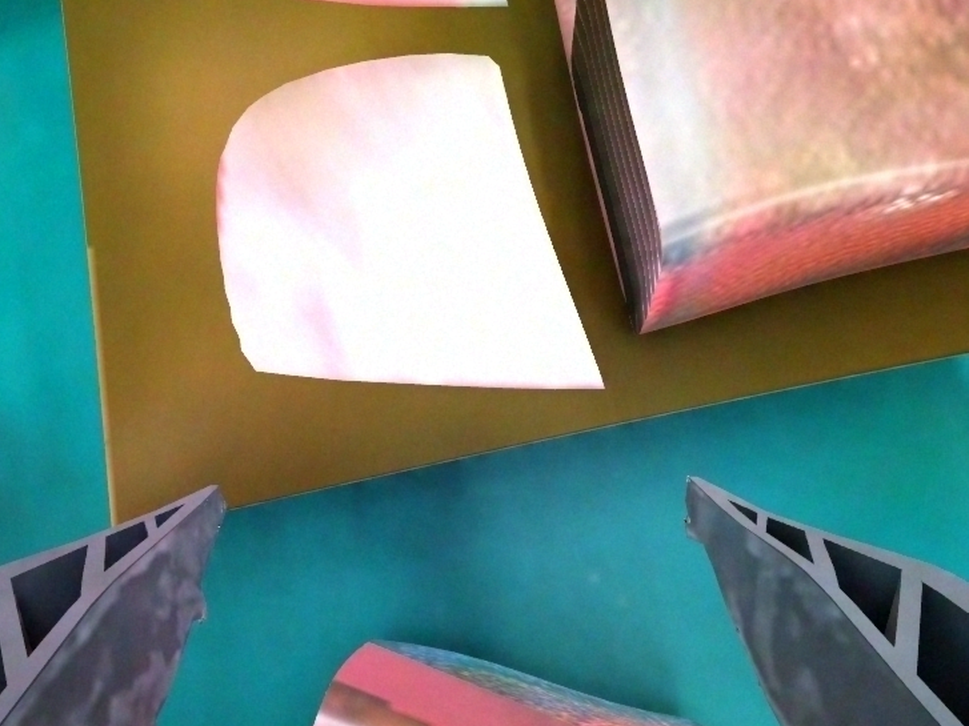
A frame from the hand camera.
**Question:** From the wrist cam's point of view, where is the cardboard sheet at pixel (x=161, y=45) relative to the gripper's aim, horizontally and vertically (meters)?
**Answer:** left by 0.110 metres; up by 0.083 metres

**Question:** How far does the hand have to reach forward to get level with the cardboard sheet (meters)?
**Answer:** roughly 0.217 metres

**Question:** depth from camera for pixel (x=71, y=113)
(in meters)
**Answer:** roughly 0.372 metres

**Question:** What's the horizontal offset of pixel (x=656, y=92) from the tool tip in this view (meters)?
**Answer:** right by 0.055 metres

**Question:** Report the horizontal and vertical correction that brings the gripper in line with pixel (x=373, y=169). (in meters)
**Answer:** left by 0.027 metres; up by 0.040 metres

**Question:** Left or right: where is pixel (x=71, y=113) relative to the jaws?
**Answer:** left

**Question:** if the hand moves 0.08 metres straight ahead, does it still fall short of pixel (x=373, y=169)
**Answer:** yes

